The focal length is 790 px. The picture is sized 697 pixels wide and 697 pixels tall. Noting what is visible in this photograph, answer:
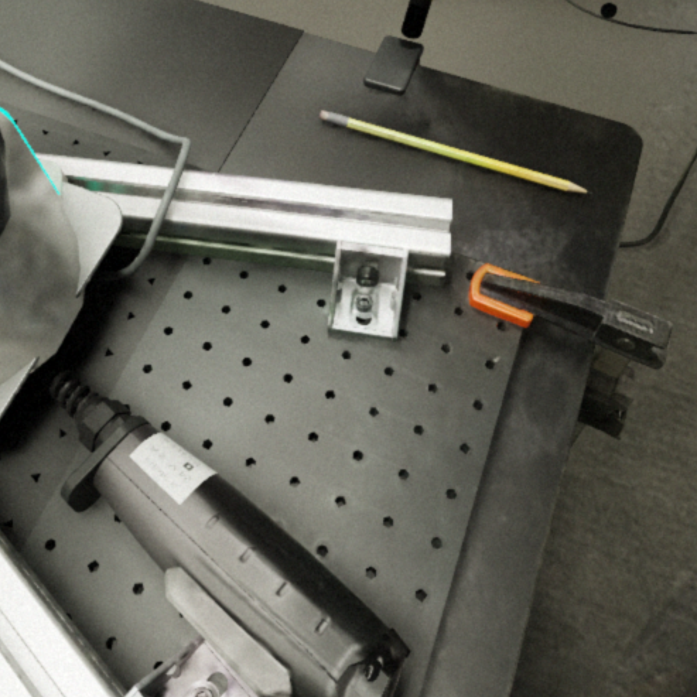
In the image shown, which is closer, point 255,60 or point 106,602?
point 106,602

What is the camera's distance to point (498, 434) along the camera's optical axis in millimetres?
457

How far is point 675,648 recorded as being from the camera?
1.172 m

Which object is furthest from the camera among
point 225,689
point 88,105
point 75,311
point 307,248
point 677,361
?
point 677,361

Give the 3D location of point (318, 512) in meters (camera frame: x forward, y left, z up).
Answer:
(0.425, 0.017, -0.080)

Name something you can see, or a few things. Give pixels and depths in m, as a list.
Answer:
- light grey cable [181,160]: 0.450 m
- yellow pencil [542,180]: 0.521 m

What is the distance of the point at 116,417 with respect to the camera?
41.1 centimetres

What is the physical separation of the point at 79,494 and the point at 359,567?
0.466ft

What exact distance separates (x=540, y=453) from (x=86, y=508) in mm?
242

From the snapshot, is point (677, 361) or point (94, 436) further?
point (677, 361)

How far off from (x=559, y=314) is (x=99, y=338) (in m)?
0.264

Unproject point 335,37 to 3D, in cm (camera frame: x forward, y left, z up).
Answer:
(162.4, 2.6, 67.5)

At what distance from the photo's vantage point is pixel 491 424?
44.7 cm

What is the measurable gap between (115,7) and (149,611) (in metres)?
0.447

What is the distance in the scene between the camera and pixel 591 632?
46.24 inches

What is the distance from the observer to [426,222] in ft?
1.515

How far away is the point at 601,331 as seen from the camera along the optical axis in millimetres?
445

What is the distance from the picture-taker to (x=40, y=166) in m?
0.414
